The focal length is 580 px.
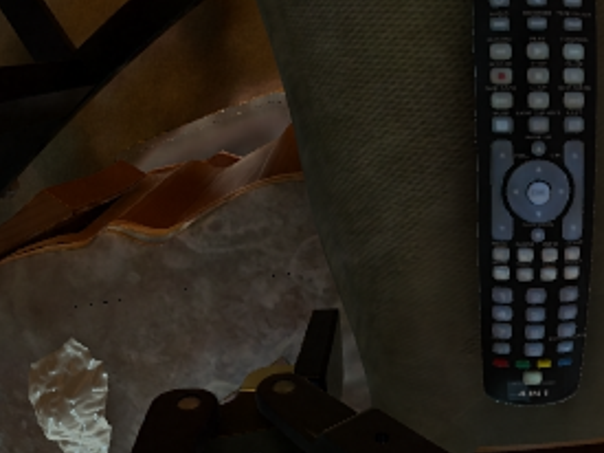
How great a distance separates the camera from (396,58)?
24.1 cm

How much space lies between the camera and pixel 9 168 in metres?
0.912

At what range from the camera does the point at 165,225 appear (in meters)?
0.489

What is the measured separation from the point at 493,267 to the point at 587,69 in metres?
0.089

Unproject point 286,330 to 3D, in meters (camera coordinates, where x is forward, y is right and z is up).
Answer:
(0.439, -0.013, -0.079)

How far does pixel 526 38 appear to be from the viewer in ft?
0.662

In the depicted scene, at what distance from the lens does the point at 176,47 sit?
3.122 ft

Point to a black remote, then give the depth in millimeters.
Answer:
(547, 267), 220 millimeters

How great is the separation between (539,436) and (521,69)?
195 mm

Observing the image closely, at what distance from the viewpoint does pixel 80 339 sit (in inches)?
18.27

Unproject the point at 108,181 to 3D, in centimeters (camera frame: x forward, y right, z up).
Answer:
(56.1, -19.4, 4.5)

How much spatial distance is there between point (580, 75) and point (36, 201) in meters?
0.440

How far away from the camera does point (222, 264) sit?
429 millimetres

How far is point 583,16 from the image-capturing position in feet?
0.641
